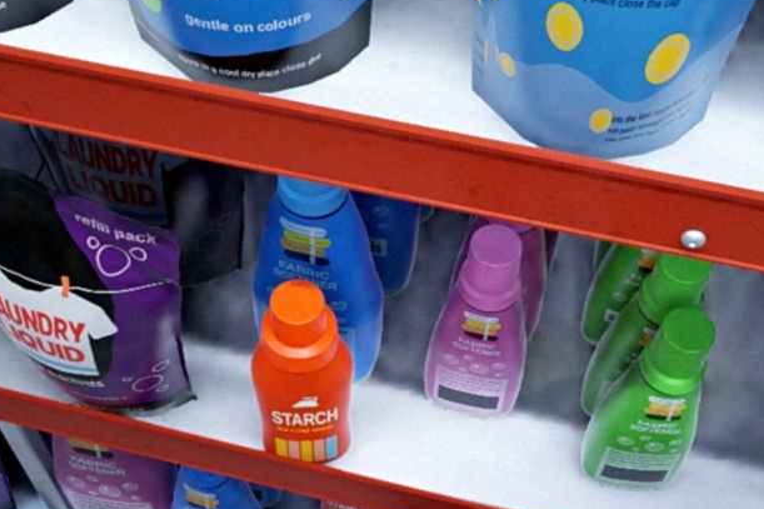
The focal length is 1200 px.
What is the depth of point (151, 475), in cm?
96.5
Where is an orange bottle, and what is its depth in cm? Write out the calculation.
Location: (316, 365)
Opposite edges: (250, 369), (352, 373)
Size in pixels = √((352 - 250)² + (373 - 369)²) = 102 px
Actual size ≈ 5.8 cm
Depth = focal length × actual size / size in pixels = 1200 × 5.8 / 102 = 68.2 cm
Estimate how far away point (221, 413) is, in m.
0.79
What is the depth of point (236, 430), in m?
0.78
